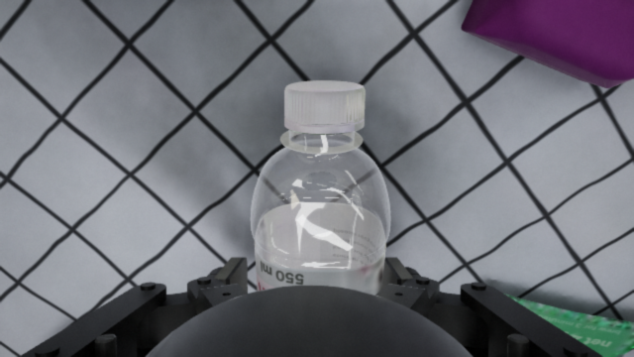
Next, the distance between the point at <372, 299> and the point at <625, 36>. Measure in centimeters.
About 13.7 centimeters.

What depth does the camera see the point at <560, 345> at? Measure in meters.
About 0.102 meters.

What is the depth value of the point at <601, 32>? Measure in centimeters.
About 13.8 centimeters.

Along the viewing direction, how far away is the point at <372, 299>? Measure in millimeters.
About 66 millimeters.

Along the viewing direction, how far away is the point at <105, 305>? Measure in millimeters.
About 128 millimeters.

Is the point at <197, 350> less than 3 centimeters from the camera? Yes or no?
No.

